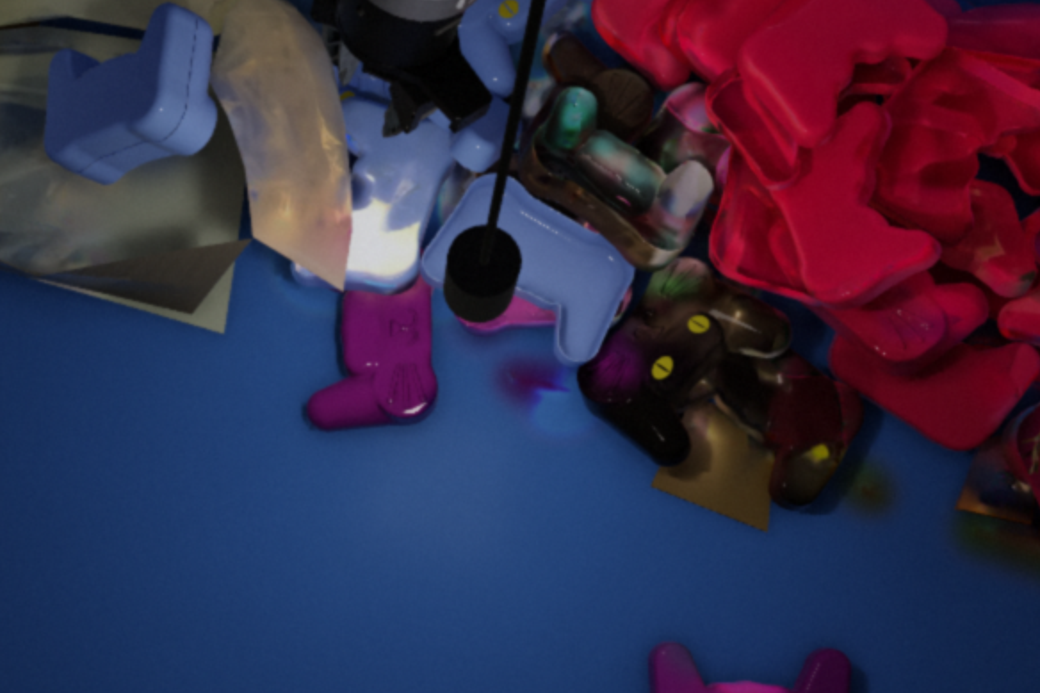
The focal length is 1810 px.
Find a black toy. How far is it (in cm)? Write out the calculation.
Position in the image: (641, 394)
Opposite edges: (620, 434), (738, 288)
Size in pixels = √((738 − 620)² + (434 − 288)²) = 188 px
Physical size ≈ 11.9 cm
Distance = focal length × physical size ÷ size in pixels = 1810 × 11.9 ÷ 188 = 114.6 cm
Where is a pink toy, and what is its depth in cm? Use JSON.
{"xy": [805, 38], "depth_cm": 112.4}
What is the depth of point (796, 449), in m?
1.140
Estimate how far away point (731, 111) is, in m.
1.149
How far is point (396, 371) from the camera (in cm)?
115.7
